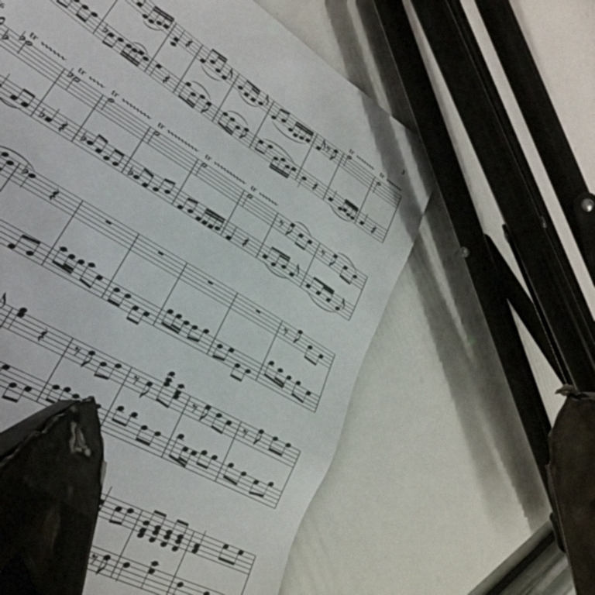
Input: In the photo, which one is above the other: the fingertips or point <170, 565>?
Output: The fingertips
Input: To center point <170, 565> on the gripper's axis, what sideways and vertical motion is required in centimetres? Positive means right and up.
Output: [-4.9, -12.7]
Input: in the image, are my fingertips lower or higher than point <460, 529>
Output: Higher
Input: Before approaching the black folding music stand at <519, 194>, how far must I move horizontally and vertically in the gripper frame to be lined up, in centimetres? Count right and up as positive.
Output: [8.3, -2.1]
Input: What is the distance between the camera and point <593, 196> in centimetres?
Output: 25.8
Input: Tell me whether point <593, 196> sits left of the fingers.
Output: No
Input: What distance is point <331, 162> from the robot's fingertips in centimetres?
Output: 20.2
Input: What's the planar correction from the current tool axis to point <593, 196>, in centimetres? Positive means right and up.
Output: [12.4, -3.0]
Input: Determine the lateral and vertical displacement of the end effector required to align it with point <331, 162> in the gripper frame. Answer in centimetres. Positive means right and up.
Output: [1.2, -2.0]
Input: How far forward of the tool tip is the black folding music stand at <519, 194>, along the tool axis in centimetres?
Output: 16.0
